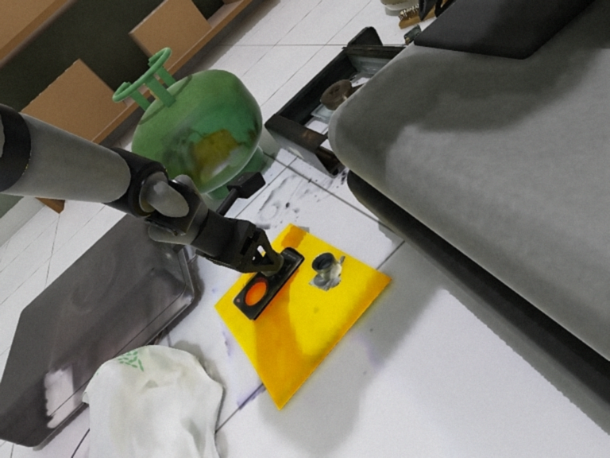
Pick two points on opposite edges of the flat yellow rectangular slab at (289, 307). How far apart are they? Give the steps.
Real span ≈ 20.6 cm
Edges: (247, 357), (339, 249)
Span in pixels = √((339 − 247)² + (357 − 249)²) = 142 px
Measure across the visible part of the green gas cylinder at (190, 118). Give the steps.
Real span ≈ 31.0 cm
Edges: (136, 81), (259, 166)
Span in pixels = √((259 − 136)² + (166 − 81)²) = 150 px
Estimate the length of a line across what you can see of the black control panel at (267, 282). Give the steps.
Real span ≈ 12.9 cm
Edges: (242, 312), (296, 250)
Span in pixels = √((296 − 242)² + (312 − 250)²) = 82 px
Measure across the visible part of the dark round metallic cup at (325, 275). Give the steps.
Real span ≈ 5.5 cm
Edges: (323, 290), (329, 252)
Span in pixels = √((329 − 323)² + (290 − 252)²) = 38 px
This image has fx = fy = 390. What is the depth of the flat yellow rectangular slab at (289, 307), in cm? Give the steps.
Distance from the camera = focal length × real span / span in pixels = 390 × 20.6 / 142 = 56.6 cm
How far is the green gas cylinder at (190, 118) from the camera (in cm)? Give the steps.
Distance from the camera = focal length × real span / span in pixels = 390 × 31.0 / 150 = 80.6 cm
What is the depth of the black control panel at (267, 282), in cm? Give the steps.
Distance from the camera = focal length × real span / span in pixels = 390 × 12.9 / 82 = 61.4 cm
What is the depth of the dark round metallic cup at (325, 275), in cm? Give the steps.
Distance from the camera = focal length × real span / span in pixels = 390 × 5.5 / 38 = 56.4 cm
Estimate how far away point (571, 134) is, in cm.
23.7
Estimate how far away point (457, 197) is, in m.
0.267
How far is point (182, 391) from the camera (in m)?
0.550
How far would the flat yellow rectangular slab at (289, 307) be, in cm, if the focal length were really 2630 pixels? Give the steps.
Distance from the camera = focal length × real span / span in pixels = 2630 × 20.6 / 142 = 381.5 cm
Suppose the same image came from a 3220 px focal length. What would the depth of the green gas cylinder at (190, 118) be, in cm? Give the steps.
Distance from the camera = focal length × real span / span in pixels = 3220 × 31.0 / 150 = 665.5 cm
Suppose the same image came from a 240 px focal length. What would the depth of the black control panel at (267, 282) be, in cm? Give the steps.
Distance from the camera = focal length × real span / span in pixels = 240 × 12.9 / 82 = 37.8 cm
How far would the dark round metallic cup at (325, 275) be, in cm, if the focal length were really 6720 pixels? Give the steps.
Distance from the camera = focal length × real span / span in pixels = 6720 × 5.5 / 38 = 972.6 cm
